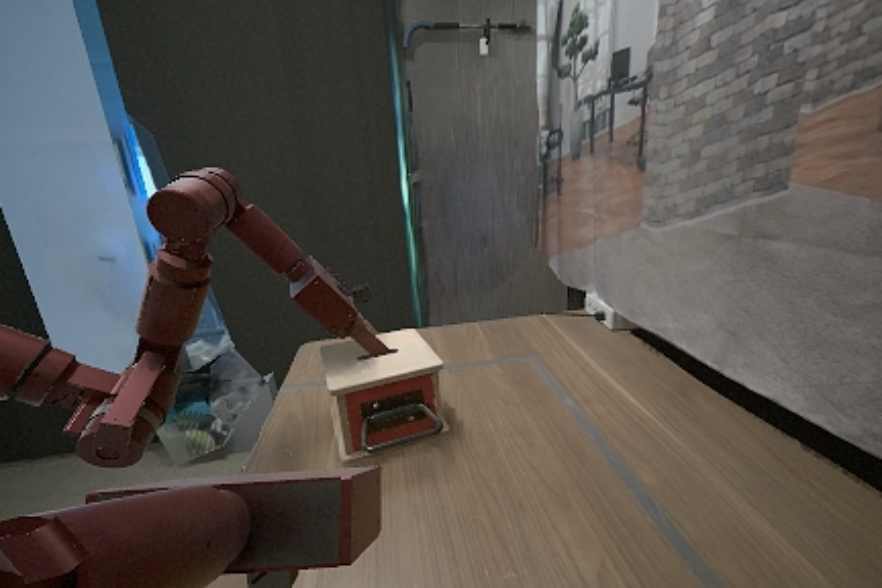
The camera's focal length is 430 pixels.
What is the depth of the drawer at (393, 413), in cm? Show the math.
True size ≈ 11.4 cm
Edges: (349, 425), (434, 404)
Size in pixels = √((434 - 349)² + (425 - 404)²) = 88 px
Distance = focal length × true size / size in pixels = 430 × 11.4 / 88 = 55.7 cm
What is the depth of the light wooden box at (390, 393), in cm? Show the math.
True size ≈ 13.8 cm
Edges: (332, 405), (438, 384)
Size in pixels = √((438 - 332)² + (405 - 384)²) = 108 px
Distance = focal length × true size / size in pixels = 430 × 13.8 / 108 = 54.9 cm
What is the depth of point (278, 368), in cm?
209.9
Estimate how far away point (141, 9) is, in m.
1.627
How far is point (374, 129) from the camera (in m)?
1.882
